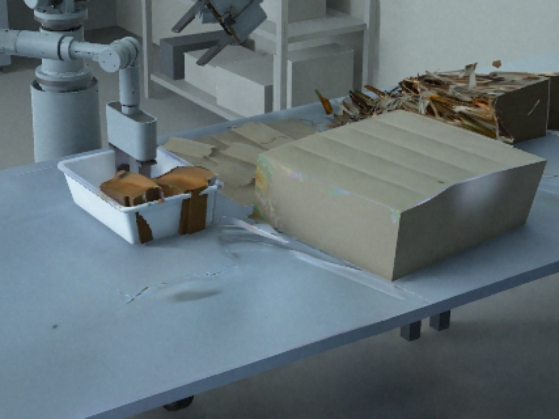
farther from camera (the spot at (140,231) vs the cardboard blank near (194,148)): The cardboard blank near (194,148)
the white plastic tray near (161,221) depth estimate: 268 centimetres
the spot at (156,189) depth (from camera): 267 centimetres
